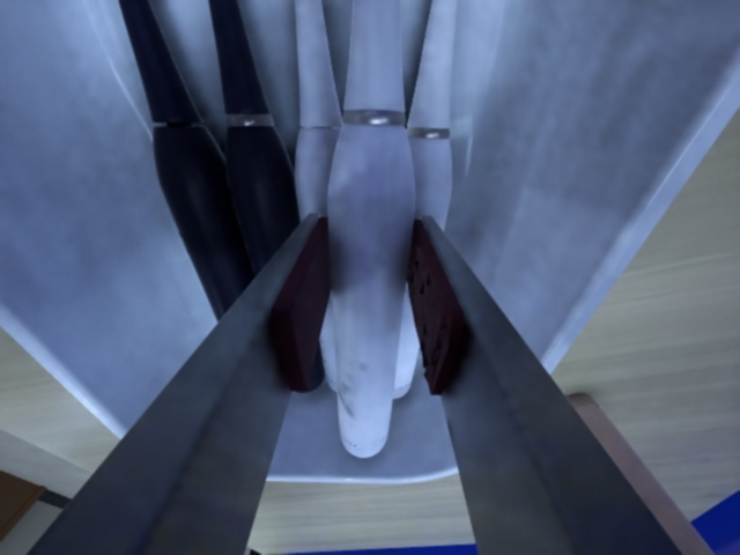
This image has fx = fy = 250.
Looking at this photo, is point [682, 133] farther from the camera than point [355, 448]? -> no
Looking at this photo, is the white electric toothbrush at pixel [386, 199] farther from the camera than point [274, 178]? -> no
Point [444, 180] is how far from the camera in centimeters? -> 8.4
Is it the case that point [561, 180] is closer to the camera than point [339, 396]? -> yes
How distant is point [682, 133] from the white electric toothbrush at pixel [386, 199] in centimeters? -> 5.3
